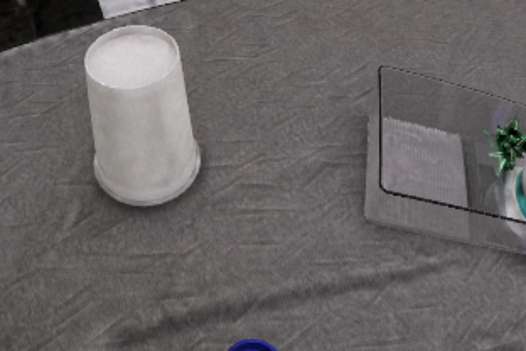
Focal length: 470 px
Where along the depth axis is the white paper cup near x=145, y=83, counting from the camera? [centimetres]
27.8
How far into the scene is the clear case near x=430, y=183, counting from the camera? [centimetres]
36.9
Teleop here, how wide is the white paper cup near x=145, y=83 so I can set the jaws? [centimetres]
6.7
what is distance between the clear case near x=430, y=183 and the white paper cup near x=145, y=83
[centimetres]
25.6
